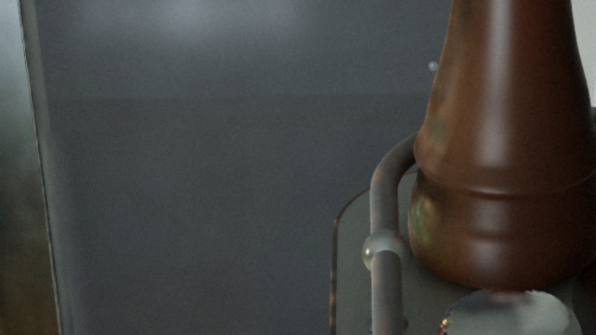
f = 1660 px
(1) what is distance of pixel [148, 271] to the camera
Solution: About 1.53 m from the camera.
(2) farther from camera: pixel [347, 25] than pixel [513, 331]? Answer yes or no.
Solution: Yes
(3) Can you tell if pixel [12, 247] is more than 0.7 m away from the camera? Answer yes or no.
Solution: Yes
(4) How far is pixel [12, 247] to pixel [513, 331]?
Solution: roughly 1.19 m
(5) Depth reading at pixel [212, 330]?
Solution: Roughly 1.55 m.
